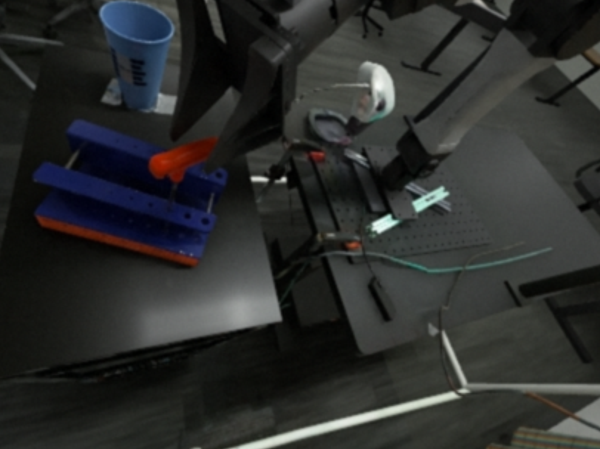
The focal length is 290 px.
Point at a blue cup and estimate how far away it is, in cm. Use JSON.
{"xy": [139, 52], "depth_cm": 38.6}
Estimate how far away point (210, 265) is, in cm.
39.6
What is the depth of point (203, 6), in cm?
19.6
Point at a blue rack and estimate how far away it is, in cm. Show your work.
Pixel: (129, 203)
Endpoints: (41, 165), (213, 225)
Apparent size = sqrt((213 - 41)^2 + (225 - 165)^2) = 182 px
Real size: about 19.0 cm
Distance from the camera = focal length * real size / apparent size = 290 * 19.0 / 182 = 30.3 cm
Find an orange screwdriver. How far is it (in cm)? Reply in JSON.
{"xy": [178, 155], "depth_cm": 25.5}
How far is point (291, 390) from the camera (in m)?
1.24
